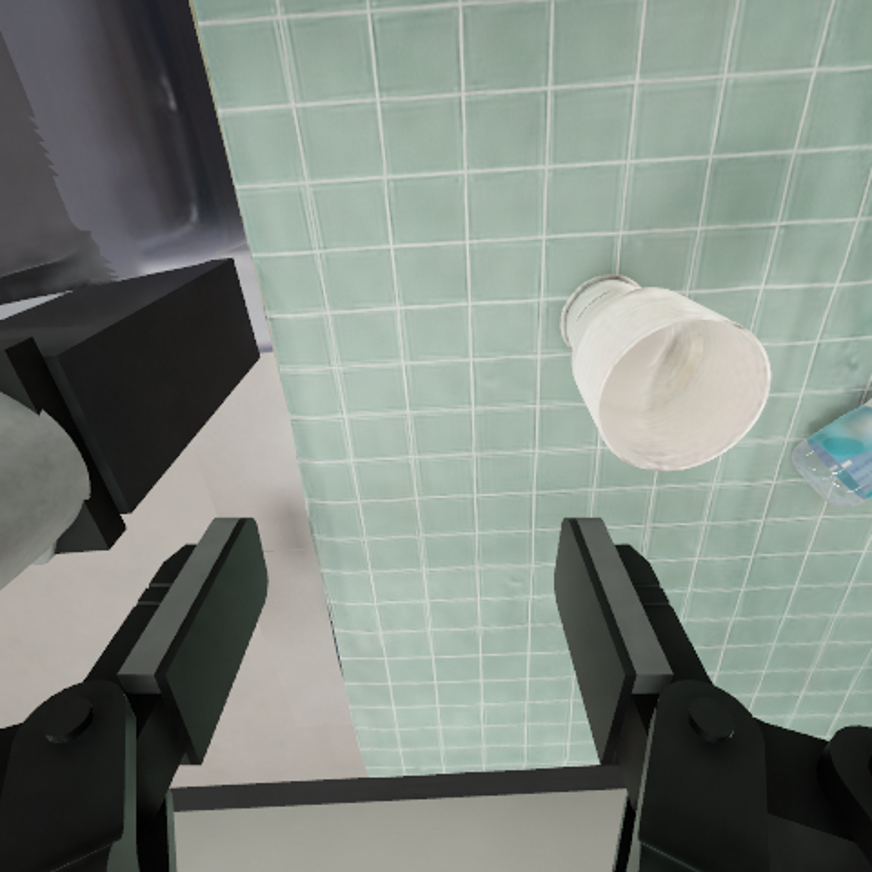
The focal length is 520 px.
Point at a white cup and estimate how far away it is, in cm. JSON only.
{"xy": [656, 398], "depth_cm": 30.7}
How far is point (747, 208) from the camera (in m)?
0.32
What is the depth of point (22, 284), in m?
0.44
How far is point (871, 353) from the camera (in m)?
0.36
